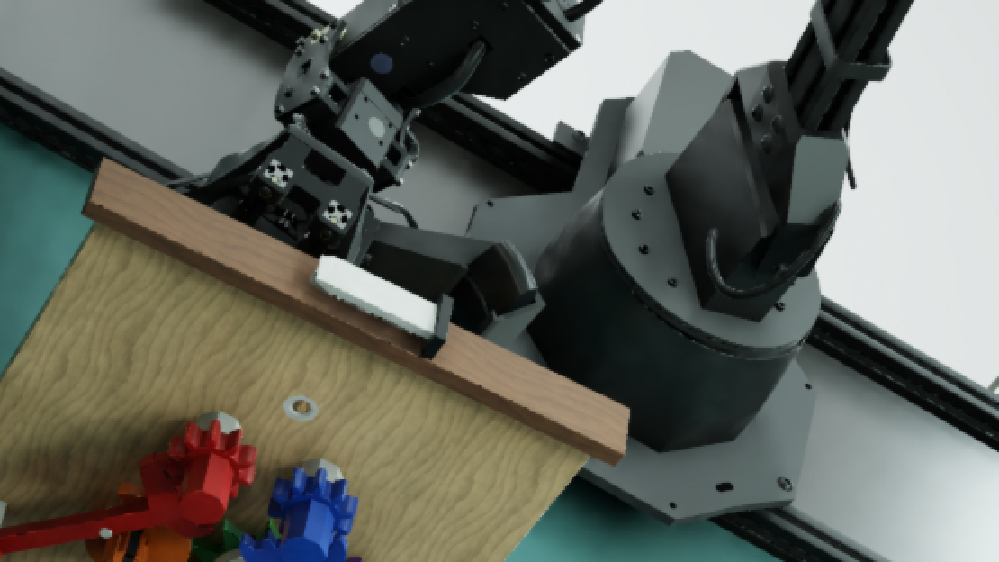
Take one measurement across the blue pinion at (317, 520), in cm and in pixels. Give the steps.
Actual size ≈ 3.3 cm
Edge pixels: (268, 505), (350, 530)
Size in pixels = √((350 − 268)² + (530 − 505)²) = 86 px
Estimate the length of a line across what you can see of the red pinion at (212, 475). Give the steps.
Actual size ≈ 3.8 cm
Edge pixels: (212, 421), (212, 521)
Size in pixels = 521 − 421 = 100 px
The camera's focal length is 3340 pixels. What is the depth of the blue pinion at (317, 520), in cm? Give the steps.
Depth = focal length × actual size / size in pixels = 3340 × 3.3 / 86 = 128.2 cm
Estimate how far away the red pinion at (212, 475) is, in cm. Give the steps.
Depth = focal length × actual size / size in pixels = 3340 × 3.8 / 100 = 126.9 cm
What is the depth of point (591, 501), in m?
1.65
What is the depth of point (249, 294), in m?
1.24
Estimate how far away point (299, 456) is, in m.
1.29
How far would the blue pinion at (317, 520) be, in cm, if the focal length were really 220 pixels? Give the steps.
Depth = focal length × actual size / size in pixels = 220 × 3.3 / 86 = 8.4 cm
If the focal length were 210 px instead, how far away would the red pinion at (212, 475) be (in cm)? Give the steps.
Depth = focal length × actual size / size in pixels = 210 × 3.8 / 100 = 8.0 cm
